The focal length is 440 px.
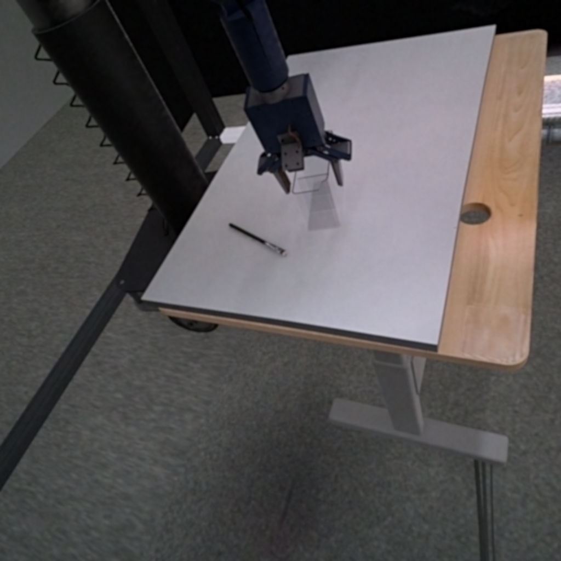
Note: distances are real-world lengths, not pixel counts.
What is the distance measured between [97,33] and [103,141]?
0.295 m

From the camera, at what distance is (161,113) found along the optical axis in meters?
1.011

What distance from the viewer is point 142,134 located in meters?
0.995

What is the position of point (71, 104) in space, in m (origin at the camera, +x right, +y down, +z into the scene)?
(-0.486, -0.410, 1.020)

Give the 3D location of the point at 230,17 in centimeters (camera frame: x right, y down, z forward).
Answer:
(-5.0, -26.1, 43.5)

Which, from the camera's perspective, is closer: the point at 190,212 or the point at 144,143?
the point at 144,143

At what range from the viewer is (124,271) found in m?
1.275

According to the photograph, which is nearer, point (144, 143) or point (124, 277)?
point (144, 143)

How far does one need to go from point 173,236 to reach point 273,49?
0.879m

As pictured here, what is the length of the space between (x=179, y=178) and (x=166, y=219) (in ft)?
0.514

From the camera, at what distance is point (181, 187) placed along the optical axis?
111.8cm

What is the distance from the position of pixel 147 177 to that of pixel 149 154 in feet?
0.227

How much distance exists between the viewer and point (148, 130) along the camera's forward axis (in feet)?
3.266

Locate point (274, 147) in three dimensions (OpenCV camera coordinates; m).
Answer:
(-0.008, -0.179, 0.587)

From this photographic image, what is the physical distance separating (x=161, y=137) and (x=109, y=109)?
0.128 metres

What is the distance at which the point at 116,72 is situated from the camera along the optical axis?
0.899m

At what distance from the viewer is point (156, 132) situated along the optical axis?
101.1 cm

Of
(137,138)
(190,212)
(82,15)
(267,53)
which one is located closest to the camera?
(267,53)

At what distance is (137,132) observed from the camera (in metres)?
0.988

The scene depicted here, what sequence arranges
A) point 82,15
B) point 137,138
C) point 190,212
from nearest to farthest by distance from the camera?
1. point 82,15
2. point 137,138
3. point 190,212

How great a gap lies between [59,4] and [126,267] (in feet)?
2.209

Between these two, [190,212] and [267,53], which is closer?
[267,53]

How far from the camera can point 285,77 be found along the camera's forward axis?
0.499 meters
